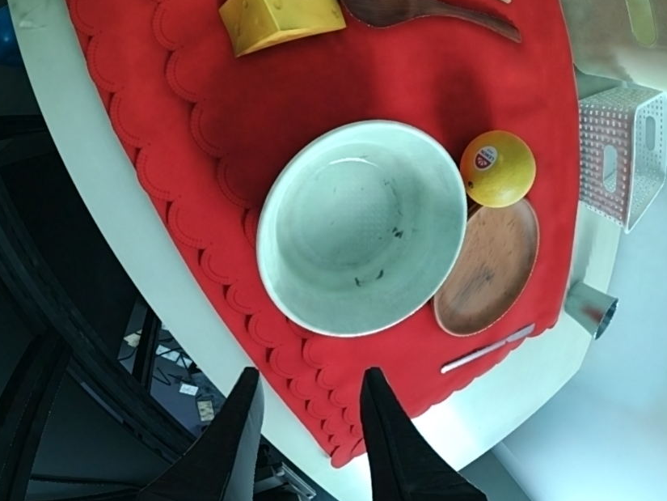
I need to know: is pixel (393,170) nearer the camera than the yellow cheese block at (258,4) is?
no
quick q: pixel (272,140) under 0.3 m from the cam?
yes
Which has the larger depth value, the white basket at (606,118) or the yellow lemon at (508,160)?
The white basket is the more distant one.
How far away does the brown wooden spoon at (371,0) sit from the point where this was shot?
That's 15.7 cm.
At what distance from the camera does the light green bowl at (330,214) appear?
About 20.1 cm from the camera.
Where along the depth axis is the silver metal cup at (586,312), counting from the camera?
About 37.2 cm.
